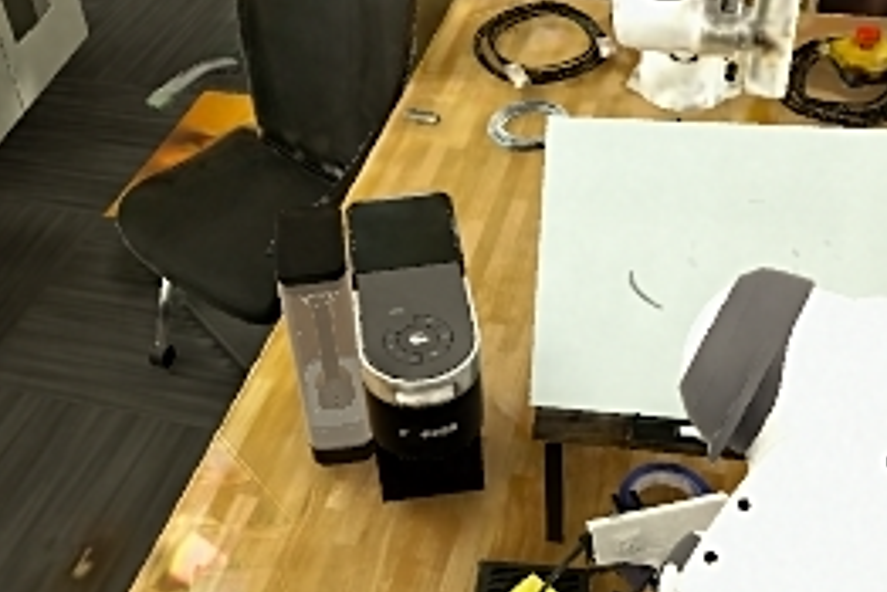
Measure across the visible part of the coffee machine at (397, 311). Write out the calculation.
True span ~ 35.5 cm
Opposite edges: (397, 197), (397, 500)
Apparent span = 500 - 197 = 303 px
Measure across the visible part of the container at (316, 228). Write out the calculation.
True span ~ 7.7 cm
Opposite edges: (274, 248), (345, 241)
Apparent span = sqrt((345 - 274)**2 + (248 - 241)**2) = 71 px
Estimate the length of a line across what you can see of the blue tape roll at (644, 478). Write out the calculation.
True span ~ 8.7 cm
Opposite edges: (619, 492), (696, 475)
Apparent span = sqrt((696 - 619)**2 + (492 - 475)**2) = 79 px
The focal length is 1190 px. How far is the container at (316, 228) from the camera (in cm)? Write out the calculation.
Distance from the camera = focal length * true span / apparent span = 1190 * 7.7 / 71 = 129.1 cm
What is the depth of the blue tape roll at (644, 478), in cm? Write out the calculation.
Distance from the camera = focal length * true span / apparent span = 1190 * 8.7 / 79 = 131.1 cm
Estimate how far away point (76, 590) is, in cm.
222.3
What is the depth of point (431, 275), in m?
1.24
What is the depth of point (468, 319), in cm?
118.1
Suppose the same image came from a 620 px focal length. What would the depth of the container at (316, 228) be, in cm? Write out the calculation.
Distance from the camera = focal length * true span / apparent span = 620 * 7.7 / 71 = 67.2 cm
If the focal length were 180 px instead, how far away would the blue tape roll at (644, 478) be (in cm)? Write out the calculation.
Distance from the camera = focal length * true span / apparent span = 180 * 8.7 / 79 = 19.8 cm
